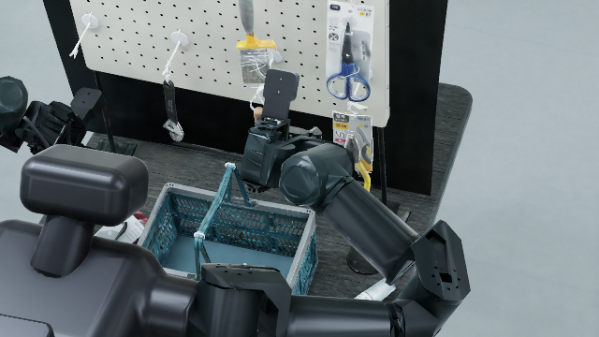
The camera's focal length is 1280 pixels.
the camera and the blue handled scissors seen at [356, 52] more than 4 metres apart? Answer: No
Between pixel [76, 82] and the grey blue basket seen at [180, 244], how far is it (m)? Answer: 0.41 metres
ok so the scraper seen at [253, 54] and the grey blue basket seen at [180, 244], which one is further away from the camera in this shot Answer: The grey blue basket
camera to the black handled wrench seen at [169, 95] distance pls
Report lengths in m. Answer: 2.32 metres
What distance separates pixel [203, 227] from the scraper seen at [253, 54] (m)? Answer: 0.31 metres
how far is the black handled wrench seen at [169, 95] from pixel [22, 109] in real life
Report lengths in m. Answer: 0.29 metres
